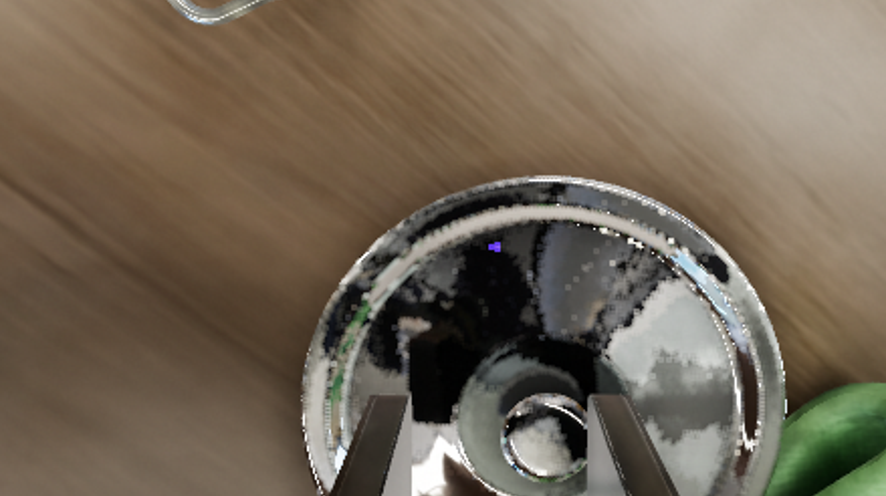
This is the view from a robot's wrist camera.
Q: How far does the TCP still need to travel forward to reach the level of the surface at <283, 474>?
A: ~1.7 centimeters
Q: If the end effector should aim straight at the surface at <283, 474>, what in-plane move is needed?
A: Left by 4.5 centimeters and down by 1.8 centimeters
